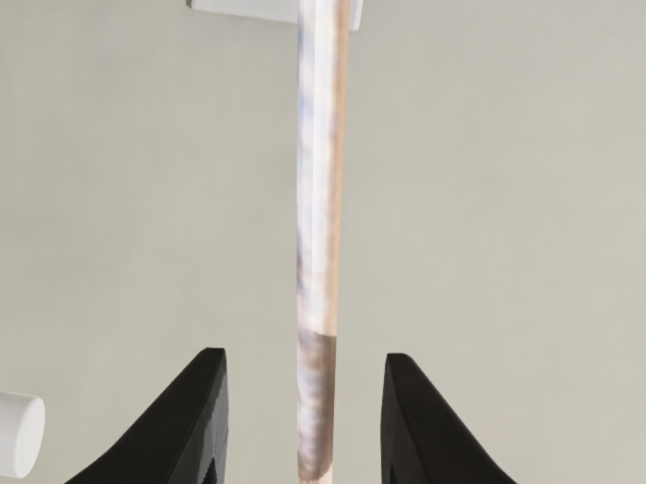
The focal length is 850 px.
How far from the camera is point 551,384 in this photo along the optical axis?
0.633 meters

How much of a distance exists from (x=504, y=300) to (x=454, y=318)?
0.124ft

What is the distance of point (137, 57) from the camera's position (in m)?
0.584

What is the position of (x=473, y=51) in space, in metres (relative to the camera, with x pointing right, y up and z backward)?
(0.102, 0.130, -0.582)

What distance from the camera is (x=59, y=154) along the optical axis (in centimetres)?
59.9

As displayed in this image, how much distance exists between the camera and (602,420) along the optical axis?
639mm

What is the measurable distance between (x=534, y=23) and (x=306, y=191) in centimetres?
52.5

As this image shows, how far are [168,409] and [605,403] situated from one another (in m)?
0.597

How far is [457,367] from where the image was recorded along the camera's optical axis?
0.631 m

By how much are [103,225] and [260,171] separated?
12.3 cm

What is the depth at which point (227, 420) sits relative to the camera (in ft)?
0.389

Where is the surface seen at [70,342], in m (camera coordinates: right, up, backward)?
(-0.190, -0.076, -0.630)

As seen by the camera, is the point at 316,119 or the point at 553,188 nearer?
the point at 316,119

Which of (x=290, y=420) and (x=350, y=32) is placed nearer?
(x=350, y=32)

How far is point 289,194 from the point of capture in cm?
60.4

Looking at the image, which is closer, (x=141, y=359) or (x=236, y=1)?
(x=236, y=1)

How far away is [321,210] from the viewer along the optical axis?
0.095 metres
